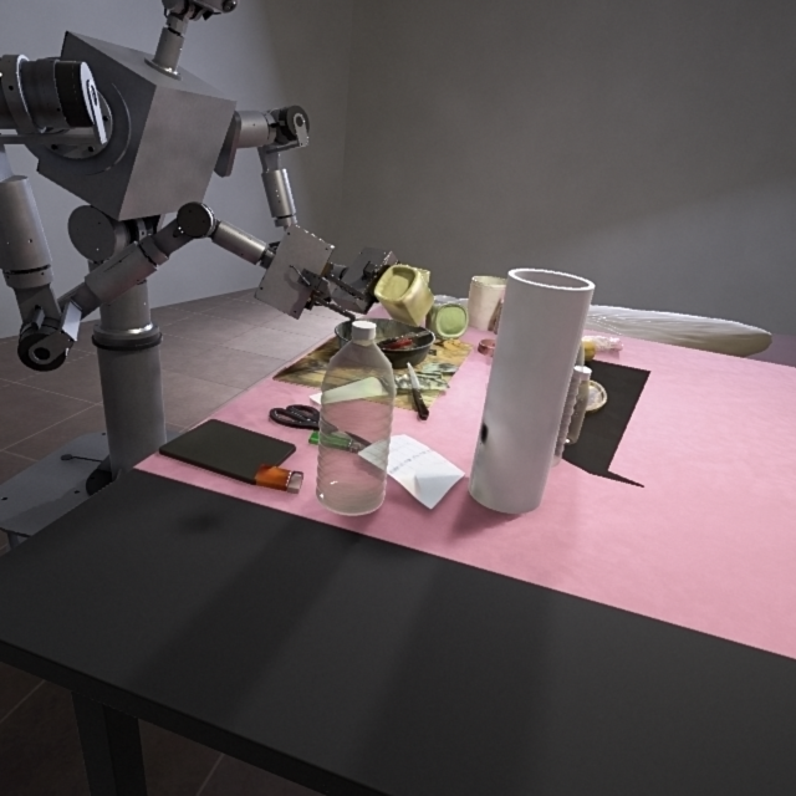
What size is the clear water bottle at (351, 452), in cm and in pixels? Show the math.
True span ≈ 21.7 cm
Opposite edges: (344, 514), (364, 339)
Span in the image = √((364 − 344)² + (514 − 339)²) = 176 px
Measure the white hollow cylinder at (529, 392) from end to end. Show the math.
True span ≈ 31.1 cm
Opposite edges: (507, 512), (552, 272)
Span in the image = √((552 − 507)² + (512 − 272)²) = 244 px
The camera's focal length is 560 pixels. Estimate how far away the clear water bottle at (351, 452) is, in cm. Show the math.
Distance = focal length × true span / span in the image = 560 × 21.7 / 176 = 69.0 cm
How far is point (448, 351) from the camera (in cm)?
130.6
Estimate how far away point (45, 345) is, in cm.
78.9
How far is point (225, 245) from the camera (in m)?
0.943
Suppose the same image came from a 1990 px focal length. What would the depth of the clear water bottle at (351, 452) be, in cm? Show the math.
Distance = focal length × true span / span in the image = 1990 × 21.7 / 176 = 245.4 cm
